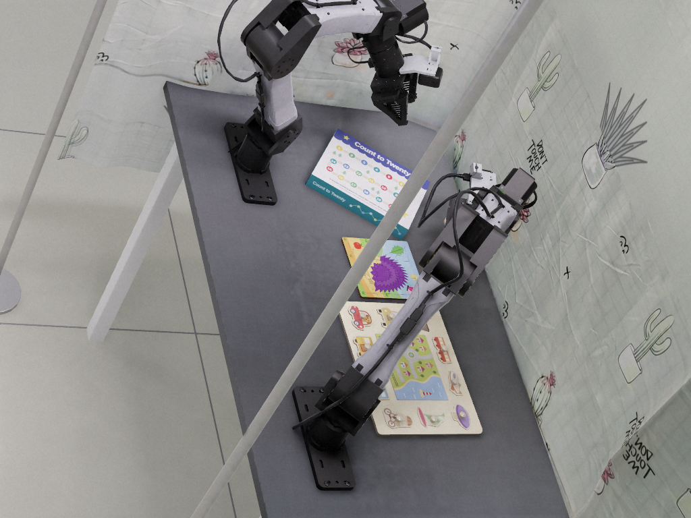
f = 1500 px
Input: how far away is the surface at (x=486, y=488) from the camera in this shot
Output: 2.61 m
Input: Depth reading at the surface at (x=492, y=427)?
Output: 2.70 m
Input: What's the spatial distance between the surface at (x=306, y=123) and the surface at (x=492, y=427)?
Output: 0.75 m
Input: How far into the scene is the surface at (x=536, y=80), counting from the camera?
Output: 2.88 m
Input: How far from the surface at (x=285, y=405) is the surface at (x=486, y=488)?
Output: 0.38 m
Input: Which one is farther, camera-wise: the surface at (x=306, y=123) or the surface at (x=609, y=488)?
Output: the surface at (x=306, y=123)
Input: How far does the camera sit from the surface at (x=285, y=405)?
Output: 2.54 m
